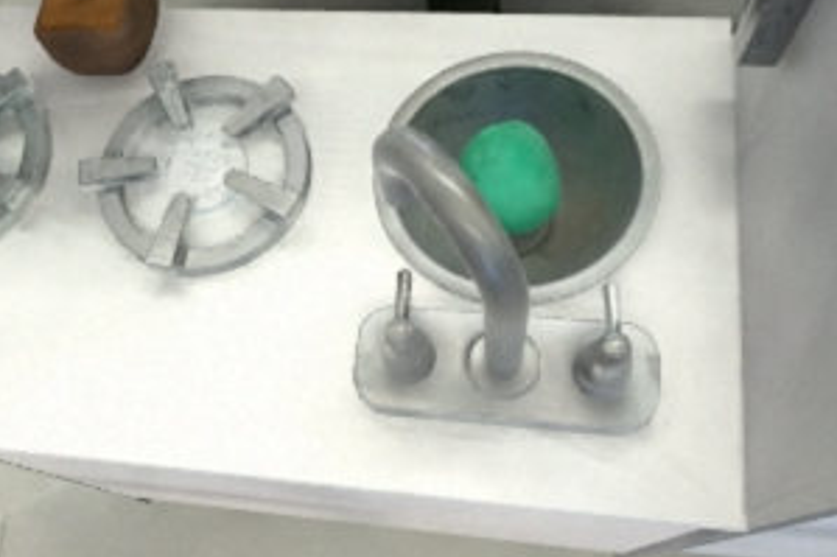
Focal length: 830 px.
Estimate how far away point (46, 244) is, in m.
0.513
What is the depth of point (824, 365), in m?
0.326
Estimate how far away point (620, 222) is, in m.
0.492
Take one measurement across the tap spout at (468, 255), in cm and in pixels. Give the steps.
Real size ≈ 11.2 cm
Endpoints: (390, 126), (523, 345)
Size in pixels = sqrt((523 - 390)^2 + (345 - 126)^2) = 256 px
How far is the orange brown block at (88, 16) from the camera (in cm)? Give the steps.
Real size ≈ 7.3 cm
Endpoints: (37, 16), (159, 16)
Size in pixels = 159 - 37 = 122 px
Depth = focal length * real size / size in pixels = 830 * 7.3 / 122 = 49.7 cm
